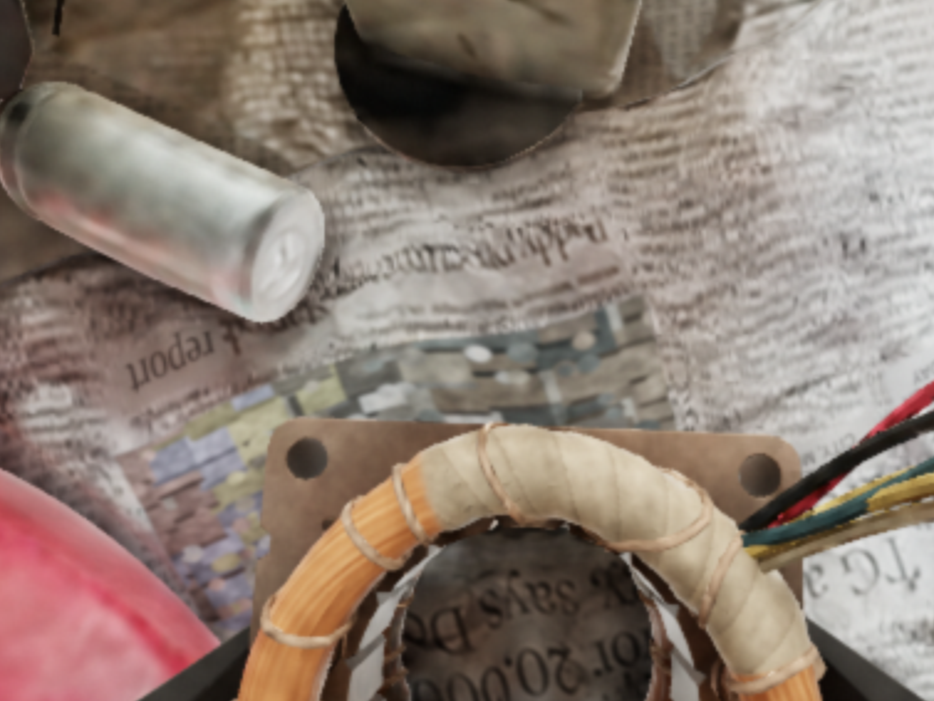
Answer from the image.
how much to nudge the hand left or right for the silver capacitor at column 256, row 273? Left 47 mm
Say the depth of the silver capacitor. 121 mm
